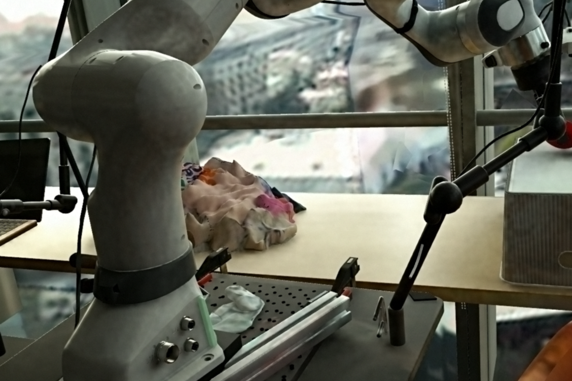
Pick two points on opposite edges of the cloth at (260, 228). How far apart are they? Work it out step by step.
True size ≈ 17.6 cm
Edges: (212, 231), (296, 226)
Size in the image = √((296 − 212)² + (231 − 226)²) = 84 px
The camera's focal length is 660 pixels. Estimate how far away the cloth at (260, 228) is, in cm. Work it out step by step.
Depth = focal length × true size / size in the image = 660 × 17.6 / 84 = 138.3 cm
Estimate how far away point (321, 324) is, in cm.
94.2
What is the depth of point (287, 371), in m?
0.89
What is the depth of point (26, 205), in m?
1.20
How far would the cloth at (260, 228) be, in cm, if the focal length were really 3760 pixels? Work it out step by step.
Depth = focal length × true size / size in the image = 3760 × 17.6 / 84 = 787.8 cm
